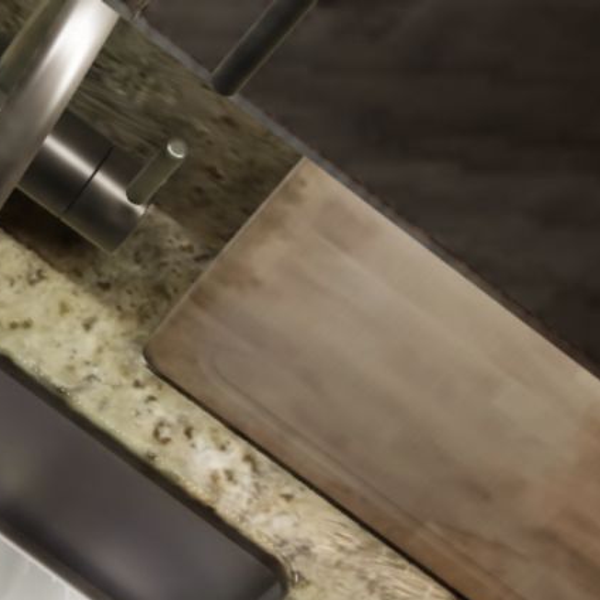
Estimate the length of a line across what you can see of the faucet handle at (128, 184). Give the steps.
Actual size ≈ 3.2 cm
Opposite edges: (100, 164), (152, 202)
Size in the image = √((152 − 100)² + (202 − 164)²) = 64 px
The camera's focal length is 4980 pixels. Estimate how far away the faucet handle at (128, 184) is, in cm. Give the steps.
Distance = focal length × actual size ÷ size in the image = 4980 × 3.2 ÷ 64 = 249.0 cm
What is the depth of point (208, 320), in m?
2.506
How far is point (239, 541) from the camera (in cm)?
255.3
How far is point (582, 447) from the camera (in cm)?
244.4
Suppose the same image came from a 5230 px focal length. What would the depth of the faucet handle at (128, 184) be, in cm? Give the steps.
Distance = focal length × actual size ÷ size in the image = 5230 × 3.2 ÷ 64 = 261.5 cm
